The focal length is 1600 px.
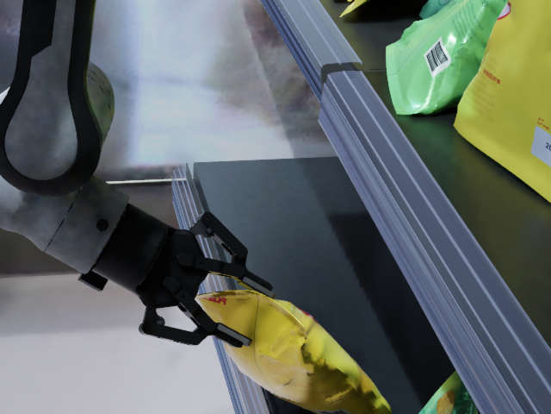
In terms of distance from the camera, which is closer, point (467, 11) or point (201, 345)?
point (467, 11)

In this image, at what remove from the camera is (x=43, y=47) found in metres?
1.38

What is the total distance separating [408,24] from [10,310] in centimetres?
100.9

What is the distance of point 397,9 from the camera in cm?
162.2

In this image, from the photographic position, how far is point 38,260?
246.9 cm

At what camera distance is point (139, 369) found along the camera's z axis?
2220mm

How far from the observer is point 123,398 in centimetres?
214.6

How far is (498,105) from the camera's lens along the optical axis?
1.23 m

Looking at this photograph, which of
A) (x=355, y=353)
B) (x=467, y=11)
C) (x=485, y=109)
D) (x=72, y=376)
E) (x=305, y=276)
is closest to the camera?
(x=485, y=109)

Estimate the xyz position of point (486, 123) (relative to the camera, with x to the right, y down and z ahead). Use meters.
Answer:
(0.166, -0.065, 1.251)

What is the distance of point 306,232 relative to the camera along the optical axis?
2.17 meters

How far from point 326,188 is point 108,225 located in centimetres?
84.1

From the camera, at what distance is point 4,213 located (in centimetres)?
150.2

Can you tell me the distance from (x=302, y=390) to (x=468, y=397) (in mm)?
276

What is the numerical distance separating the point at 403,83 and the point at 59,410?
91.8 cm

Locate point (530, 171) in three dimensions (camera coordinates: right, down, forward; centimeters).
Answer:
(19.2, -2.7, 119.7)

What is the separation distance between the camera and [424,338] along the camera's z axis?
6.217ft

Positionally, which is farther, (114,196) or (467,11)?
(114,196)

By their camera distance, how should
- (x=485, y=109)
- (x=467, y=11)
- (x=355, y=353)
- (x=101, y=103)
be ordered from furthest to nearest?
(x=355, y=353) → (x=101, y=103) → (x=467, y=11) → (x=485, y=109)

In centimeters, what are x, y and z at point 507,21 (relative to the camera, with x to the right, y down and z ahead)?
(17.8, -14.2, 122.1)

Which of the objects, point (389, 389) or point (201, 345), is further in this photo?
point (201, 345)

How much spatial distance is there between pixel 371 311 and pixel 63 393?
0.47 meters

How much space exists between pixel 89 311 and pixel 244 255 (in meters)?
0.85
